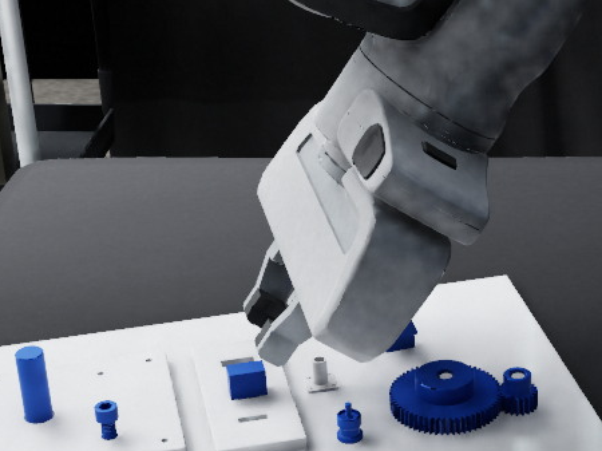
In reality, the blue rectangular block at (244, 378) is 0.9 inches wide.
